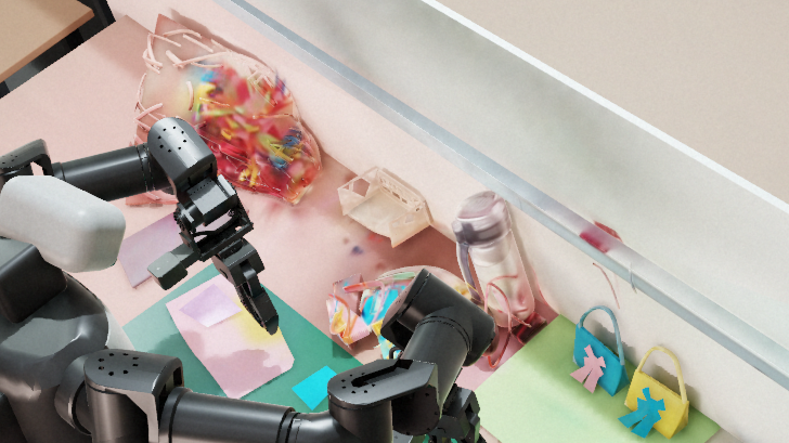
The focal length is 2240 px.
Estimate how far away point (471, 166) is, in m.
3.36
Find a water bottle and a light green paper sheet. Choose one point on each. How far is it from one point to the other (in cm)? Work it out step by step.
Water bottle: pixel (499, 268), depth: about 342.9 cm
Light green paper sheet: pixel (535, 382), depth: about 341.6 cm
Gap across the image: about 18.5 cm
Depth gap = 342.9 - 341.6 = 1.3 cm
Distance = sqrt(gap across the image^2 + depth gap^2) = sqrt(18.5^2 + 1.3^2) = 18.5 cm
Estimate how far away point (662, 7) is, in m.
3.96
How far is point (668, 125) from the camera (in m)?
3.74
